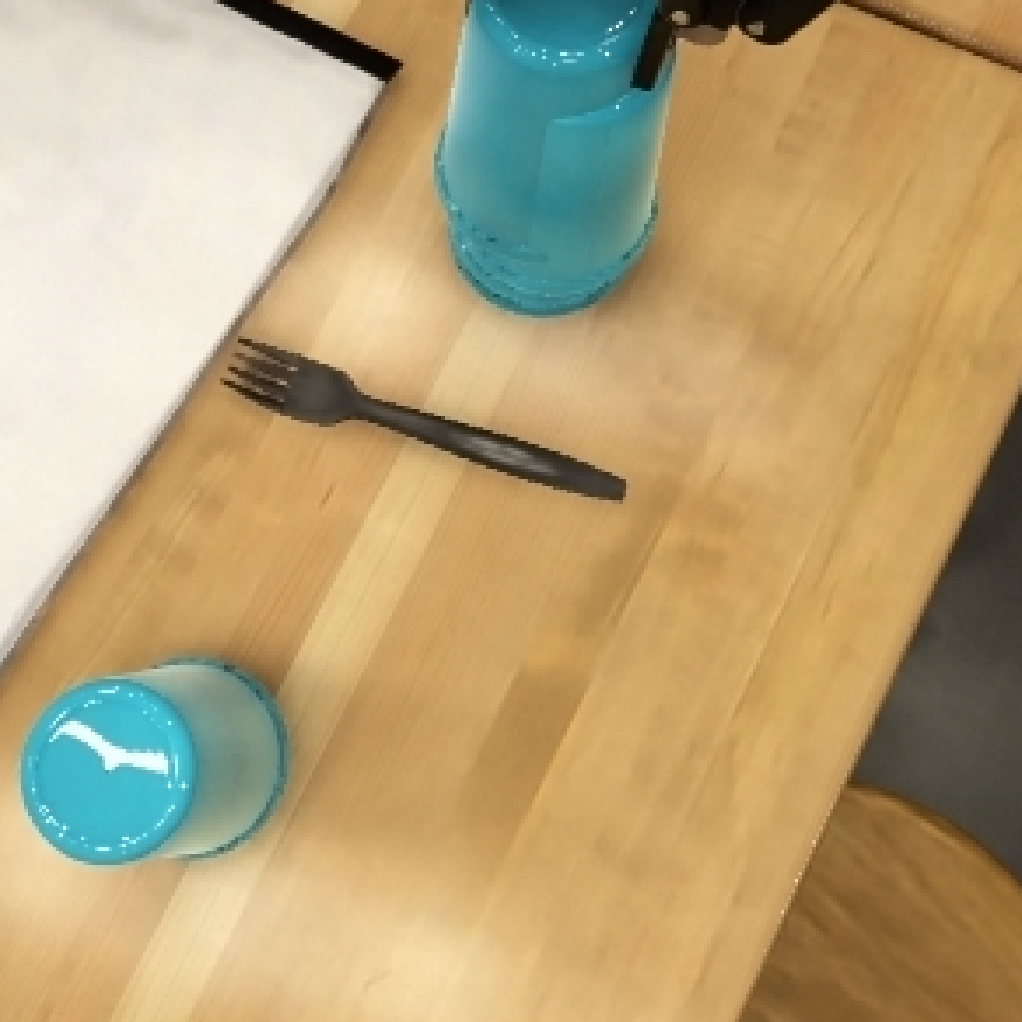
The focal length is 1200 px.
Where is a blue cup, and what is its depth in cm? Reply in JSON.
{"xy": [558, 22], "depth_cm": 32.5}
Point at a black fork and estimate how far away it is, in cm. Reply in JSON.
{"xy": [330, 407], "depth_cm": 48.2}
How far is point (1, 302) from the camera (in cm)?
50.1
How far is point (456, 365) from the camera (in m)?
0.48
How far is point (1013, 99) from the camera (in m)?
0.48
